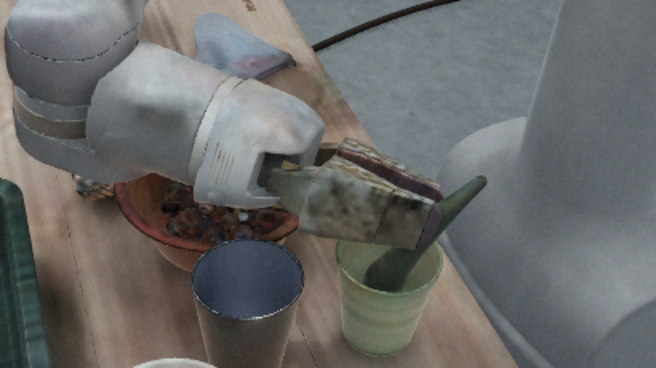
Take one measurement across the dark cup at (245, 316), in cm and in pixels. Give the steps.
Real span ~ 6.8 cm
Edge pixels: (195, 302), (291, 329)
Span in pixels = sqrt((291 - 195)**2 + (329 - 302)**2) = 100 px
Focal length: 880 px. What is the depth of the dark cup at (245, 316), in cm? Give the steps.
Depth = focal length * real span / span in pixels = 880 * 6.8 / 100 = 59.8 cm
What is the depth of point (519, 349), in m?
1.075
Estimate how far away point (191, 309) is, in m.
0.701
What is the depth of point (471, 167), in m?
1.170
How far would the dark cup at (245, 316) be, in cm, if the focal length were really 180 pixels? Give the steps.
Depth = focal length * real span / span in pixels = 180 * 6.8 / 100 = 12.2 cm
